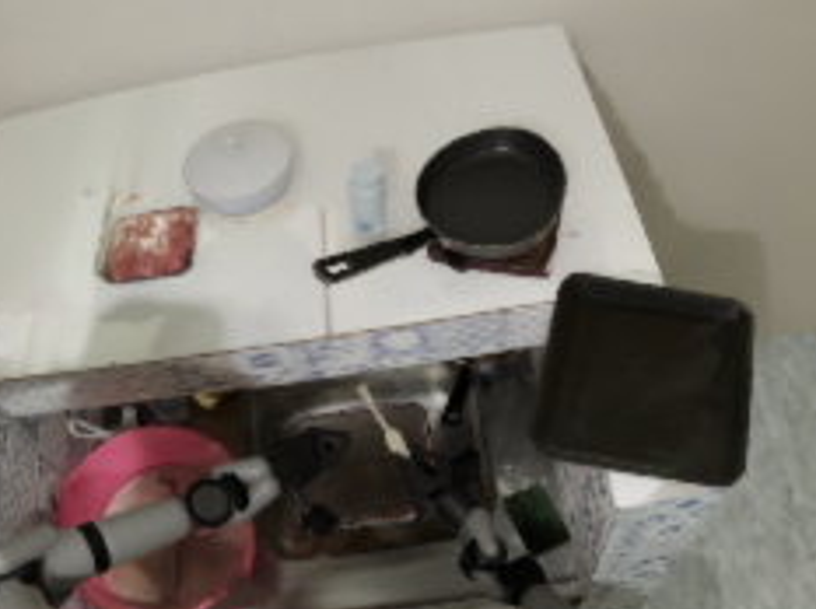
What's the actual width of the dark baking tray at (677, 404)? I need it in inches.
9.7
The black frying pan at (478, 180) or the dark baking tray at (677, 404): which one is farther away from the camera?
black frying pan
